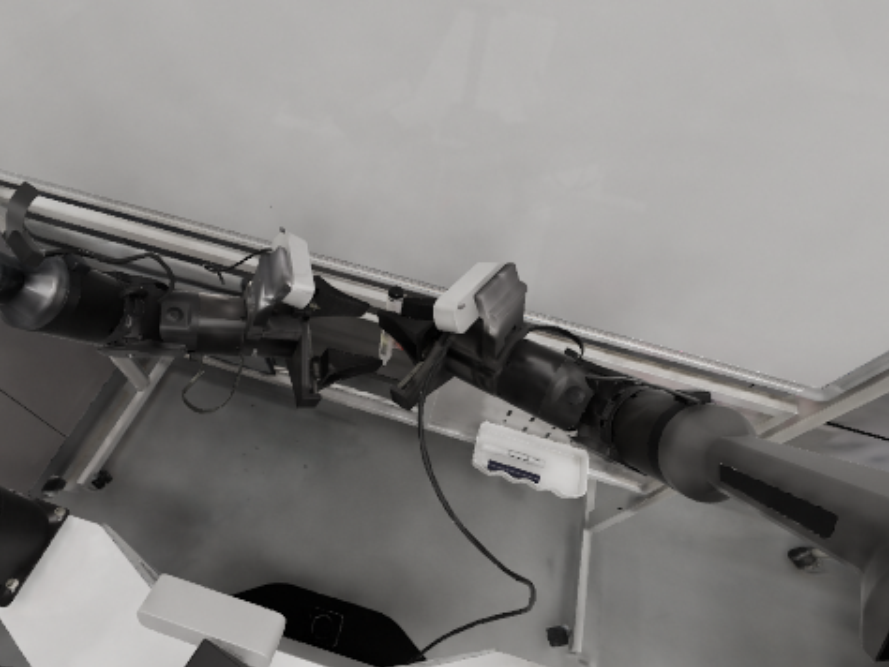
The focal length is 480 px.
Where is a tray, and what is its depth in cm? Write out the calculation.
Position in the image: (557, 471)
Edge pixels: (476, 441), (586, 475)
Apparent size = √((586 − 476)² + (475 − 441)²) = 115 px
True size ≈ 19.9 cm
Distance = focal length × true size ÷ apparent size = 480 × 19.9 ÷ 115 = 83.1 cm
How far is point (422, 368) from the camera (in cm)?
40.3
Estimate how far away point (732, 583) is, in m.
1.186
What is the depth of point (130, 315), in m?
0.380
